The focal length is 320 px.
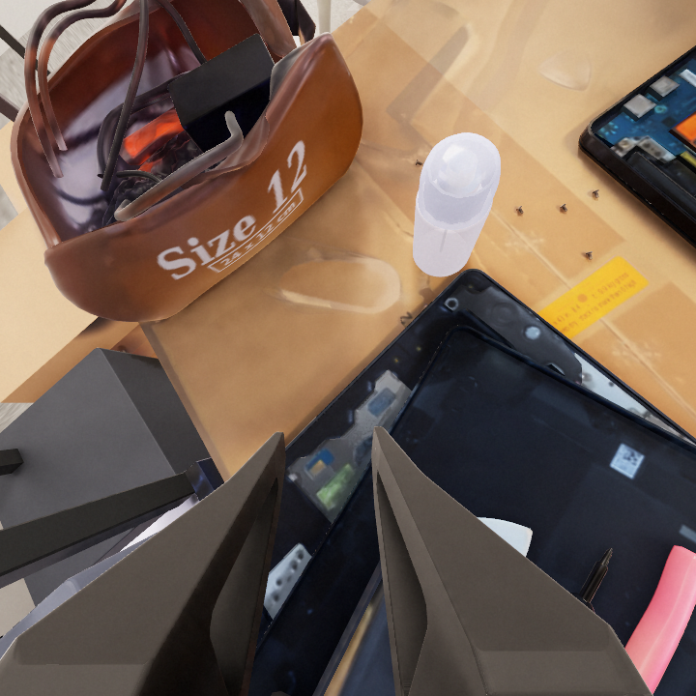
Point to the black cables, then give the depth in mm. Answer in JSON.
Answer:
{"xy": [117, 119], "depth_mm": 220}

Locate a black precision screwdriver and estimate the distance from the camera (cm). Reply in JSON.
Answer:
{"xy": [593, 585], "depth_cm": 16.6}

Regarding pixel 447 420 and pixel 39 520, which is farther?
pixel 39 520

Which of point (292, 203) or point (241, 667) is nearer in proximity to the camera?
point (241, 667)

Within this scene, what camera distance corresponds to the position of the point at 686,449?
17.7cm

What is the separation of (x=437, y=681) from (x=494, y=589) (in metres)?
0.019

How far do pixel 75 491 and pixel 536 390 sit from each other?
810mm

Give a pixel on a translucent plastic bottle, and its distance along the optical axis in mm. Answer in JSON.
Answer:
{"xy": [448, 248], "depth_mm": 189}

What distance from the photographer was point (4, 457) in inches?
24.65

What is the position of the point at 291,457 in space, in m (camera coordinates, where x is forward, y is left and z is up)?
(0.223, 0.039, -0.076)

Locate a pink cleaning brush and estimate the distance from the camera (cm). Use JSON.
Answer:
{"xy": [674, 589], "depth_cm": 16.0}

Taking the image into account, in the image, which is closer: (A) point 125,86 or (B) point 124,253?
(B) point 124,253

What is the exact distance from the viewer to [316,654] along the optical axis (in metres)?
0.192

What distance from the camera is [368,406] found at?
0.218m

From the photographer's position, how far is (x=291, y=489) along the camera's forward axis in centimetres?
21.9

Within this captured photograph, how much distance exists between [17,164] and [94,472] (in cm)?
63.4

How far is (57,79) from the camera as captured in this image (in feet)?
0.588

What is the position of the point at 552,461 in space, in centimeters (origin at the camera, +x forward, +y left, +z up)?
(18.9, -11.8, -6.6)

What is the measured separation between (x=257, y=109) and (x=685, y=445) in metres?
0.300

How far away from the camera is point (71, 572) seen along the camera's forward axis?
1.945 feet

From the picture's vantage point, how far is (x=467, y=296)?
0.708 feet
